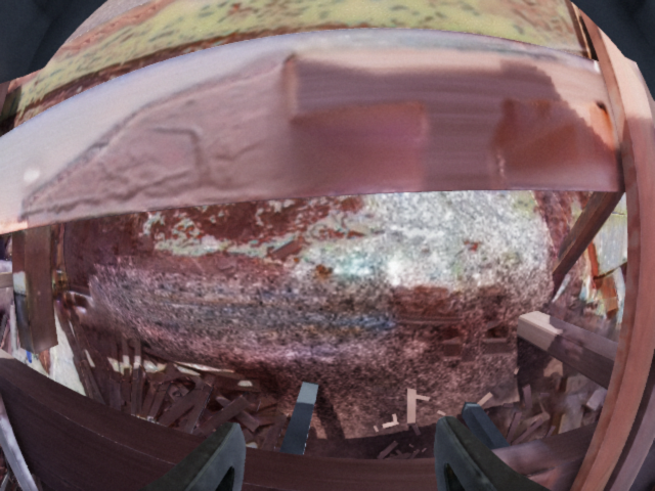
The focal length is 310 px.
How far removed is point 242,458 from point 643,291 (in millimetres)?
238

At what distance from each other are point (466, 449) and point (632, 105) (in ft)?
0.769

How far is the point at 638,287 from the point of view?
0.123 m

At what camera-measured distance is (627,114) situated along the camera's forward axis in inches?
4.76

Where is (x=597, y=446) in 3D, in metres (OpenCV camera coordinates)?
(0.197, 0.147, 0.129)

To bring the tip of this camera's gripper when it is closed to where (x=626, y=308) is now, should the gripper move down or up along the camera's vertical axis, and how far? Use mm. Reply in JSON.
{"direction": "up", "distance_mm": 20}

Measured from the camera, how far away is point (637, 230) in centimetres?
12.5

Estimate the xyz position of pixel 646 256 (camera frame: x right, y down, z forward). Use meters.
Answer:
(0.204, 0.007, 0.122)

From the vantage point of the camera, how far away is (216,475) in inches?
2.44

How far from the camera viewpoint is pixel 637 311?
0.403 ft

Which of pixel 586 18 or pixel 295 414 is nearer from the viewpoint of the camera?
pixel 586 18

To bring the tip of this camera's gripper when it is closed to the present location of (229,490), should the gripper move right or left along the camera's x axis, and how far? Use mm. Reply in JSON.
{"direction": "left", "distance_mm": 33}

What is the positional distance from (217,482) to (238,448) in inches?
0.78

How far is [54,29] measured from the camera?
0.028 feet

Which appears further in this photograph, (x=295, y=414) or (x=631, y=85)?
(x=295, y=414)

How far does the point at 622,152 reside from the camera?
13.2cm

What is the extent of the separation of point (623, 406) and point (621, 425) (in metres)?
0.019

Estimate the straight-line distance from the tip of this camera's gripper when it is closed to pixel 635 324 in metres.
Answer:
0.197

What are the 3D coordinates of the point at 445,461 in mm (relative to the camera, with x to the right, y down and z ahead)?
(35, 64, 72)

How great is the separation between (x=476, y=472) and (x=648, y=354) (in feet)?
0.668

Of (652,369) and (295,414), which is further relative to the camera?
(295,414)

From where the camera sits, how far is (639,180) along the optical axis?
122 mm

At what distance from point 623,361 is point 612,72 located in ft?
0.644

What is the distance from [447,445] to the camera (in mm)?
72

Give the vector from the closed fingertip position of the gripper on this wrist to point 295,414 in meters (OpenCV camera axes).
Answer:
(-0.073, 0.302, 0.506)
